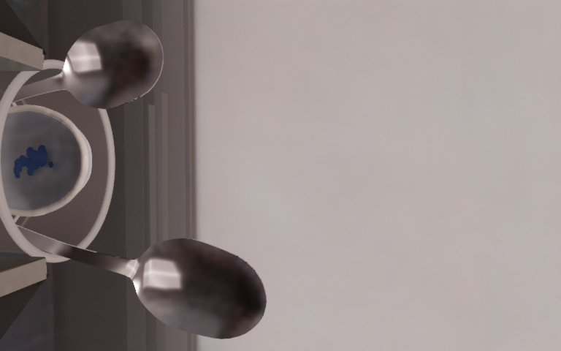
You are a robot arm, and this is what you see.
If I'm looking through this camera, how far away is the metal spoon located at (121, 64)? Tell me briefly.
The depth is 8.3 inches.
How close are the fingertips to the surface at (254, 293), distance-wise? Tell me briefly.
My estimate: 3.7 inches.
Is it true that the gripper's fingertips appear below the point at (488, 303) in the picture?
No.
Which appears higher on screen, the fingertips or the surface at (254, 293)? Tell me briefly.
In the image, the fingertips appear higher than the surface at (254, 293).
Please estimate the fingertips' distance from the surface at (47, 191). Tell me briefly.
1.8 inches.
